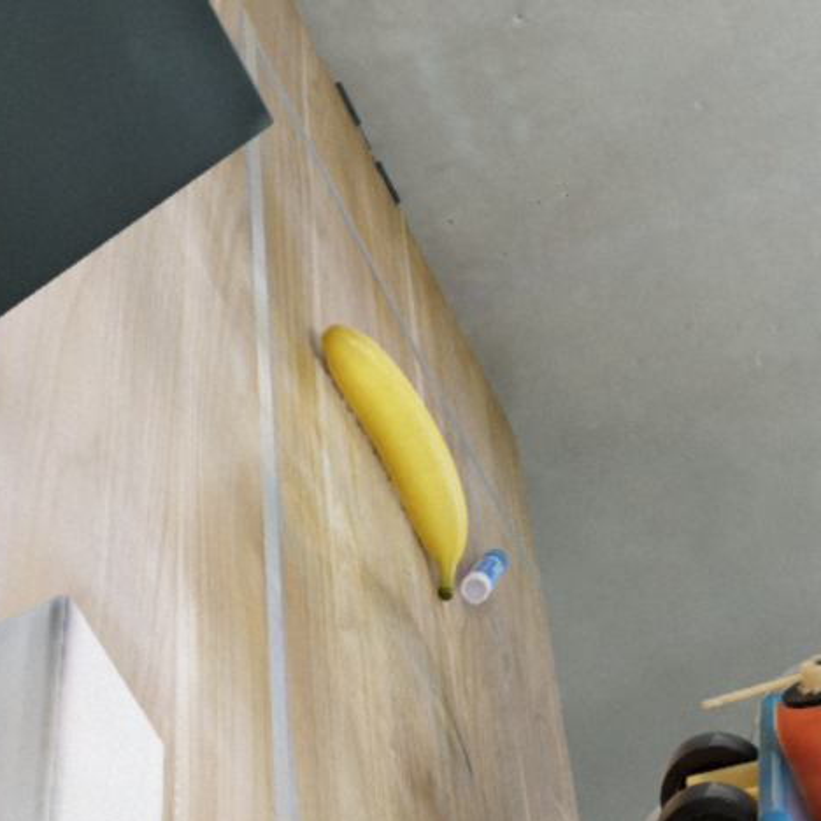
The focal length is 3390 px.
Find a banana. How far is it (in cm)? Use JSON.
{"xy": [441, 528], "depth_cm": 203.7}
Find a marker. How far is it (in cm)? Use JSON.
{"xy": [474, 586], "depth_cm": 210.9}
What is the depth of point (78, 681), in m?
1.10
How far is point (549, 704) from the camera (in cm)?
225.9
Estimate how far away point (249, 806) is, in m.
1.43
